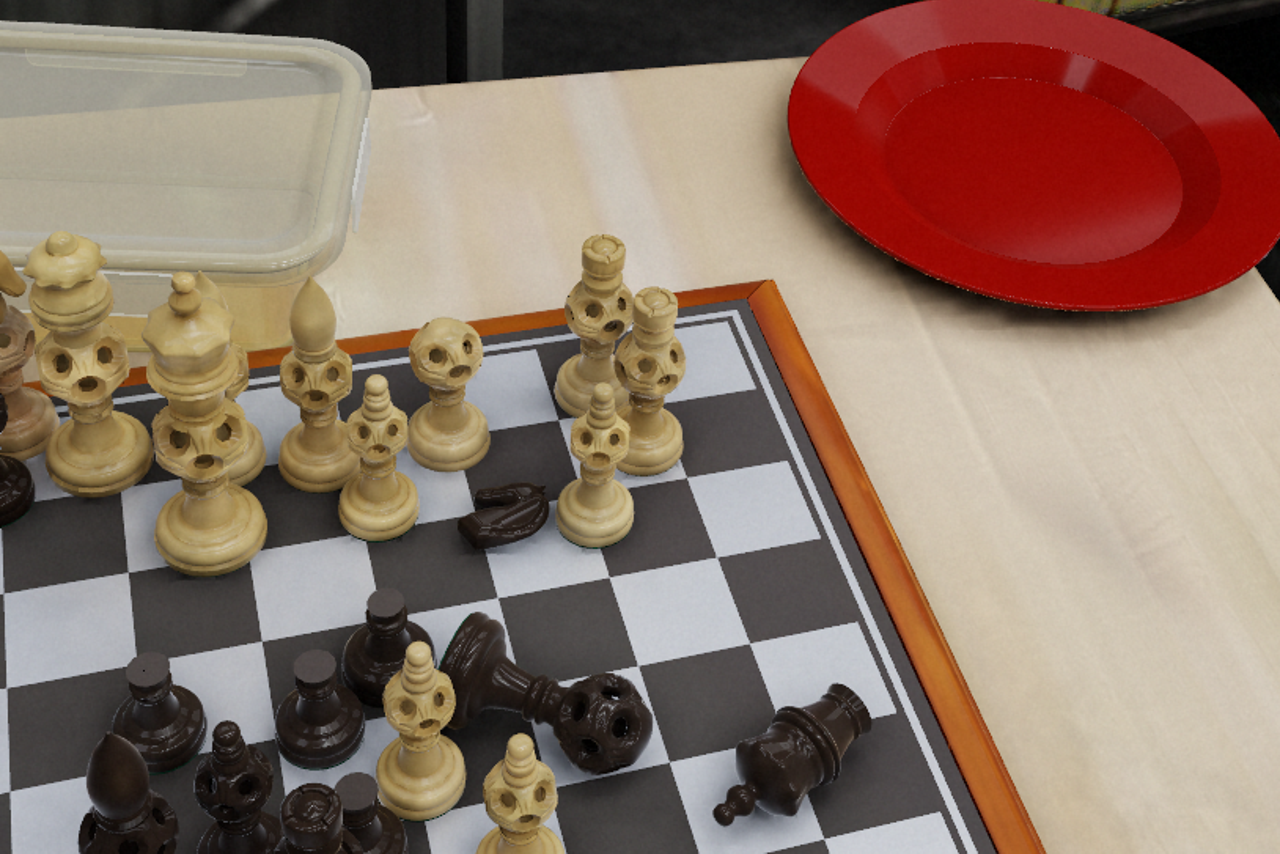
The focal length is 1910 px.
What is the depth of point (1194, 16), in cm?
156.7
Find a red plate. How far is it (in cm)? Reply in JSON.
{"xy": [974, 151], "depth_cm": 91.7}
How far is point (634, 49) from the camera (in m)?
1.43
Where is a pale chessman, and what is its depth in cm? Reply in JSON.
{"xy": [453, 422], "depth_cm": 69.9}
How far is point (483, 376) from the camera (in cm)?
74.2
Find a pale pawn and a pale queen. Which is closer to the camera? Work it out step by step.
Pale pawn: pixel (519, 829), depth ≈ 54.9 cm
Pale queen: pixel (120, 461), depth ≈ 67.6 cm
Compare the depths: 54.9 < 67.6
Closer to the camera: pale pawn
